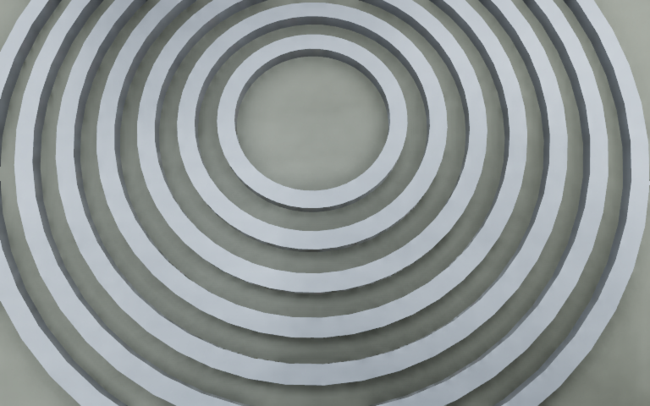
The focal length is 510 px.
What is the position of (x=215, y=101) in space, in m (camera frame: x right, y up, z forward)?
(-0.016, 0.015, 0.073)

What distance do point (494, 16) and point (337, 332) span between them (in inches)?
2.08

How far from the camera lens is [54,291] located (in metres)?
0.063

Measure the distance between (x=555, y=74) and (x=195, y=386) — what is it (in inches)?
2.60

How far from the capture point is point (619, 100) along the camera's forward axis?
0.072m

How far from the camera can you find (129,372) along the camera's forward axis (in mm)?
61

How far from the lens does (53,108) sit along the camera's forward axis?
73 millimetres

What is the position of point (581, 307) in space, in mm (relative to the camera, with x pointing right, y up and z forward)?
(33, -13, 65)

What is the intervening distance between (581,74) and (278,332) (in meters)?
0.056

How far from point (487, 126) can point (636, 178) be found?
2.1 centimetres

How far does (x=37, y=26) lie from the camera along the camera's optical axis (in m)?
0.075

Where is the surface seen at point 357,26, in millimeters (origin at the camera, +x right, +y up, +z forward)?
(5, 26, 75)

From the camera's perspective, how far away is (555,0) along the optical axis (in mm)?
78

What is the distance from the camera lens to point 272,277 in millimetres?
64

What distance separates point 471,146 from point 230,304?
38 millimetres

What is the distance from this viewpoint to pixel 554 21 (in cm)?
7.5

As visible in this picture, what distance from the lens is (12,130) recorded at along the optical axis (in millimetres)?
72
